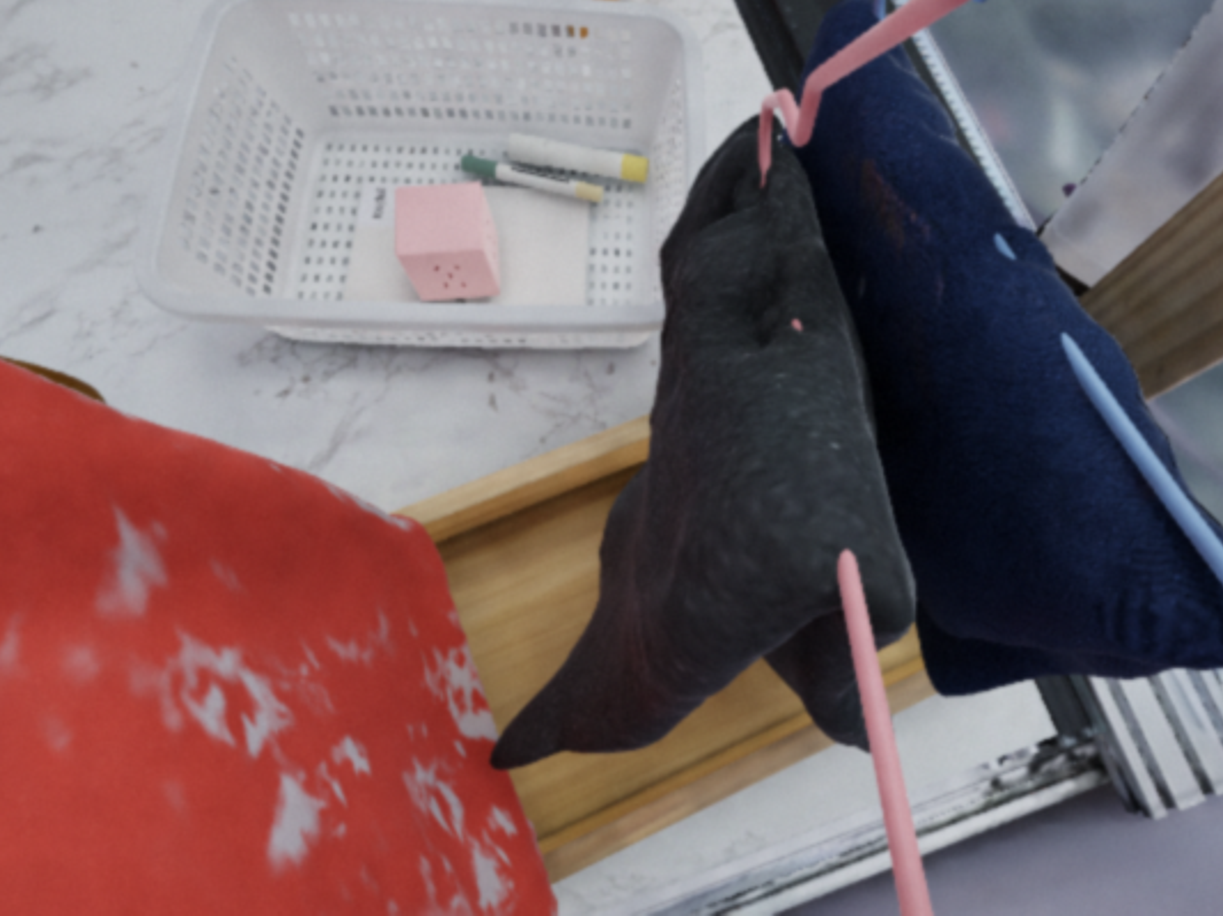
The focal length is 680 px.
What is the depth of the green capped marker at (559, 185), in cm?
55.7
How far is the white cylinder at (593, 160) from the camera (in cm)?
55.3
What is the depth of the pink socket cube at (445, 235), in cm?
47.9
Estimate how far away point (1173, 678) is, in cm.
47.9
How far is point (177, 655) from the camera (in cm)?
16.1
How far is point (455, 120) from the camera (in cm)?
56.7
